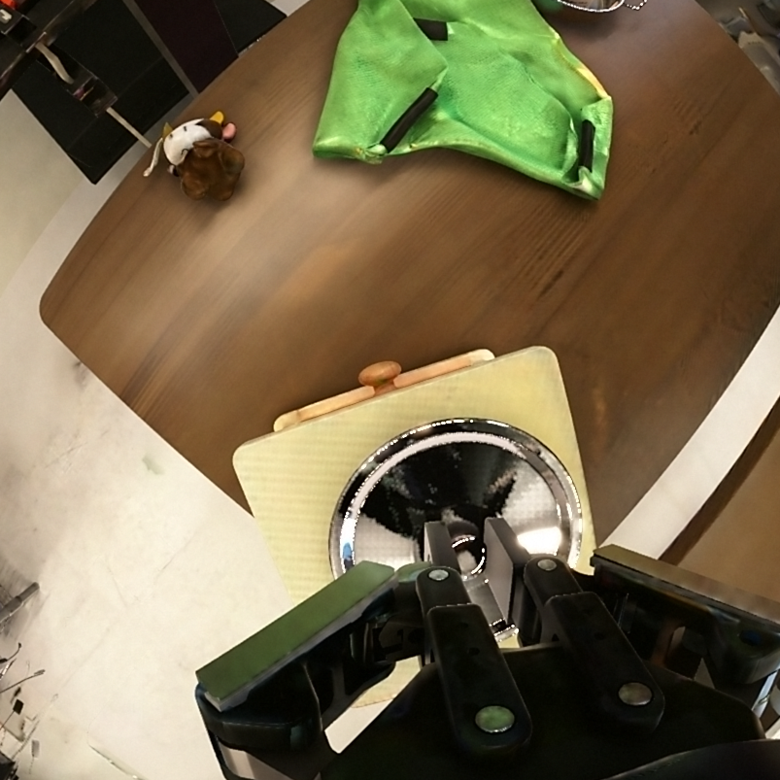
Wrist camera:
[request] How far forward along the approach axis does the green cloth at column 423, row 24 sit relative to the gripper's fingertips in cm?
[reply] 14.6
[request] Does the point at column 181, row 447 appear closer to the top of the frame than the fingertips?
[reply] yes
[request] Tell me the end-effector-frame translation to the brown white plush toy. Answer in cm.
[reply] 12.5 left, 18.4 up, 12.5 forward
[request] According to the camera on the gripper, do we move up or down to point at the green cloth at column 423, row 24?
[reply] up
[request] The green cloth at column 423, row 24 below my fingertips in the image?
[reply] no
